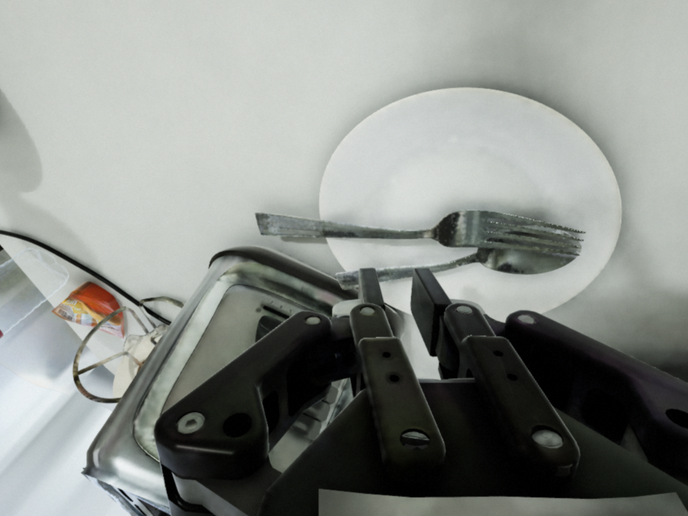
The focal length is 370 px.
From where the picture was taken, the spot at pixel <342, 250> is about 10.6 in away.
The estimated depth of the orange bag at <94, 302> from the camera is 18.8 in.
Relative to the camera, the wire holder at <78, 353> sits at a depth of 15.6 in.
Between the silver fork at <457, 229> and the spot at pixel <491, 361>, the one closer to the camera is the spot at pixel <491, 361>.
The range from the camera to the spot at pixel <151, 42> is 9.0 in.
As far as I can tell, the spot at pixel <534, 287> is 9.5 in from the camera.
